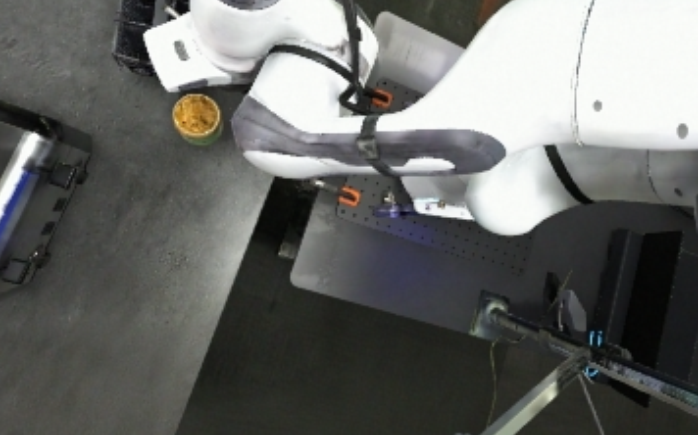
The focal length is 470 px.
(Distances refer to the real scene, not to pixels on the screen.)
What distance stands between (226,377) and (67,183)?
4.299ft

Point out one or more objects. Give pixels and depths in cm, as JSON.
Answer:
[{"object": "peanut butter jar", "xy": [202, 120], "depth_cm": 77.9}]

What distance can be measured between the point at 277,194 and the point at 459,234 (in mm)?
1026

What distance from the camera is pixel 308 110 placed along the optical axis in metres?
0.403

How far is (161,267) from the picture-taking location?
875 mm

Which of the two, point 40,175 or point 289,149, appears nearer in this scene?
point 289,149

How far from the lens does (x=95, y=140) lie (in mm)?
844

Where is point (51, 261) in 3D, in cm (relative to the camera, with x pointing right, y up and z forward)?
(-48.1, -6.6, 83.8)

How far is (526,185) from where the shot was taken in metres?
0.531

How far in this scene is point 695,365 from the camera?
116.7 cm

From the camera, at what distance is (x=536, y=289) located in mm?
1051

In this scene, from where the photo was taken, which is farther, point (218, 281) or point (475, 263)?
point (475, 263)

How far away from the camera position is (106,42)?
84.1 centimetres

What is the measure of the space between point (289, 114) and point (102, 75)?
0.600 meters

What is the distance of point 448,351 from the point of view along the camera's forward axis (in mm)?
2058

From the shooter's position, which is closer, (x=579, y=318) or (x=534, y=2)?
(x=534, y=2)

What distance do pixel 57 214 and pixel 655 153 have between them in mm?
851

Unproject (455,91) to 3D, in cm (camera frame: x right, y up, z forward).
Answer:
(7.6, 8.9, 31.1)
